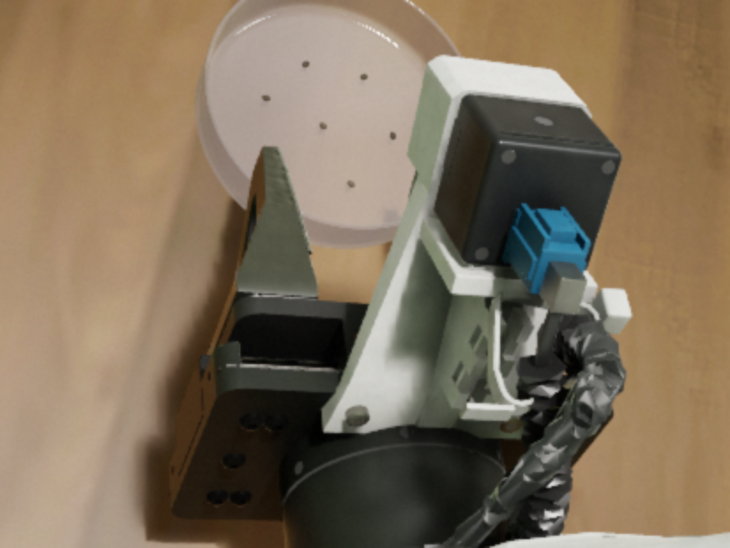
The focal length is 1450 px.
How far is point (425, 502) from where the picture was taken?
Around 332 mm.

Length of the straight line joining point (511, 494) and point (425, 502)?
Around 69 mm.

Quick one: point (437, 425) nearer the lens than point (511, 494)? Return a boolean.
False

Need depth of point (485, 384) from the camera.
Around 321 mm.

